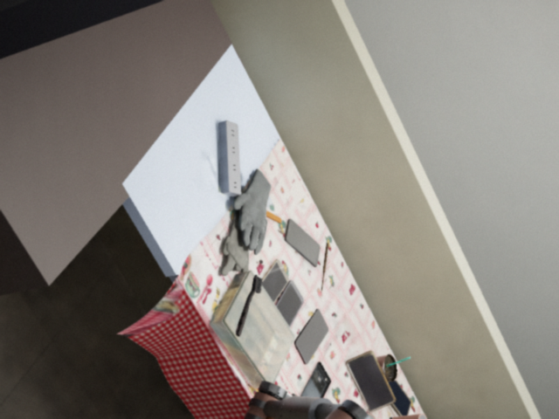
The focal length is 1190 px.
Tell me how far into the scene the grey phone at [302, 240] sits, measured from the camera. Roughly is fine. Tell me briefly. About 326 cm from the camera.
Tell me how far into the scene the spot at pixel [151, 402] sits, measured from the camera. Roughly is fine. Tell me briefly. About 387 cm from the camera.
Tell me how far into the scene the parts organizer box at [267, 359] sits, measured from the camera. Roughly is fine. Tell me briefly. About 296 cm from the camera.
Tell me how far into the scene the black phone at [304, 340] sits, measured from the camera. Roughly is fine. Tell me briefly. About 318 cm from the camera.
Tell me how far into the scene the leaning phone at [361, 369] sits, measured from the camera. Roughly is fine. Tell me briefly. About 335 cm from the camera.
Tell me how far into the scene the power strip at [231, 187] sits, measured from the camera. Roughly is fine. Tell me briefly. About 300 cm from the camera.
